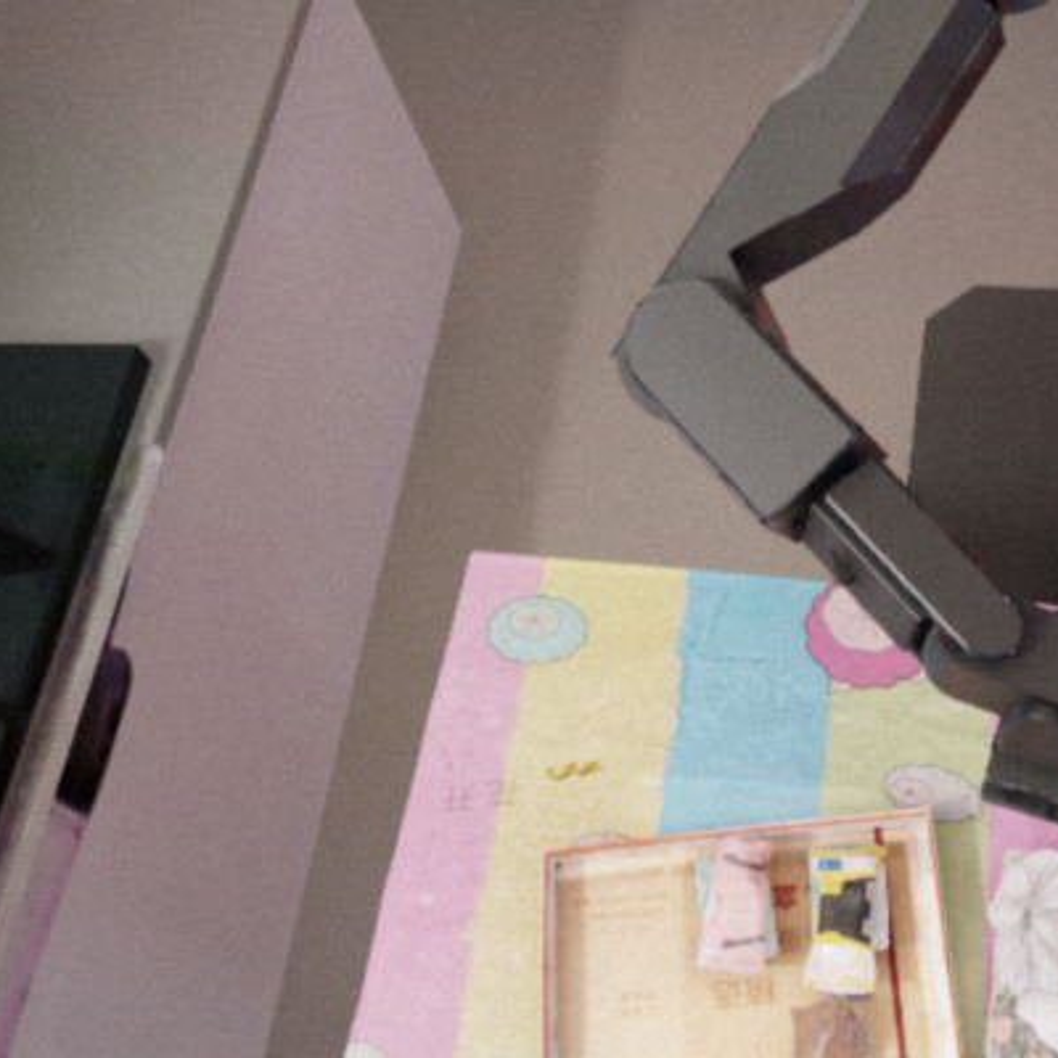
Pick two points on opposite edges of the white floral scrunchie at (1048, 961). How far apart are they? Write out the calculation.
True size ≈ 9.6 cm
Edges: (1054, 851), (1054, 993)
Size in the image = 993 - 851 = 142 px
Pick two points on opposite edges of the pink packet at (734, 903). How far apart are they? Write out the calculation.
True size ≈ 10.2 cm
Edges: (729, 973), (740, 835)
Size in the image = sqrt((740 - 729)^2 + (973 - 835)^2) = 138 px
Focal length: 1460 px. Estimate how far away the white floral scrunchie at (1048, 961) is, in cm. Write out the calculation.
Depth = focal length * true size / size in the image = 1460 * 9.6 / 142 = 98.7 cm
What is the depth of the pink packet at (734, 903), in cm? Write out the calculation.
Depth = focal length * true size / size in the image = 1460 * 10.2 / 138 = 107.9 cm
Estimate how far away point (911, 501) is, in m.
0.906
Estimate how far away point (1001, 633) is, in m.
0.875
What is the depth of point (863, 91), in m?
0.931
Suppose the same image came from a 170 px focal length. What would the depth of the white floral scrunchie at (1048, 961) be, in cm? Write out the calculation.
Depth = focal length * true size / size in the image = 170 * 9.6 / 142 = 11.5 cm
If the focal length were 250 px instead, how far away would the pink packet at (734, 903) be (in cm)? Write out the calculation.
Depth = focal length * true size / size in the image = 250 * 10.2 / 138 = 18.5 cm
